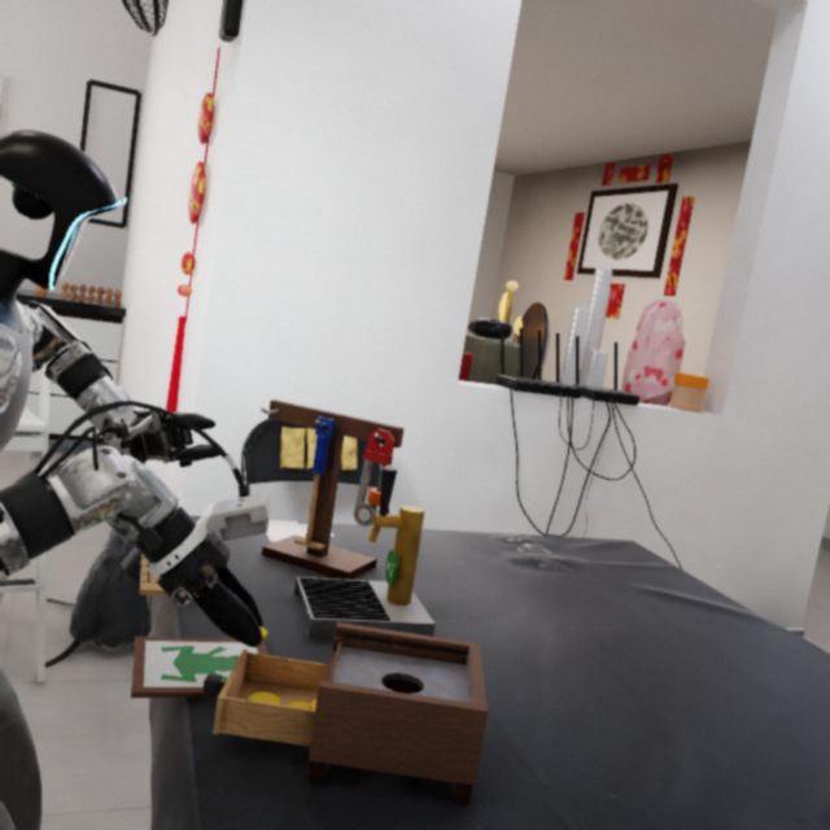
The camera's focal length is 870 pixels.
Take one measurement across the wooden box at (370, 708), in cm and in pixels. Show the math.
Real size ≈ 26.4 cm
Opposite edges: (203, 683), (484, 726)
Size in pixels = √((484 − 203)² + (726 − 683)²) = 284 px
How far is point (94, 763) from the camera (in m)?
2.023
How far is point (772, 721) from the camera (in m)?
1.000
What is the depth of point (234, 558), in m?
1.282
